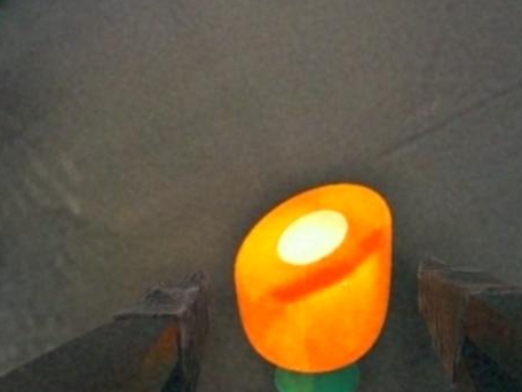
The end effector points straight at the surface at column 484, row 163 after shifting 0.045 meters to the right and 0.020 meters up.
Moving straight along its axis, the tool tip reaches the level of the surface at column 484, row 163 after 0.020 meters.
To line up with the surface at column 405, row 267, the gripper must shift right.
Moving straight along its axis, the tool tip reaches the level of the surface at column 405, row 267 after 0.012 meters.
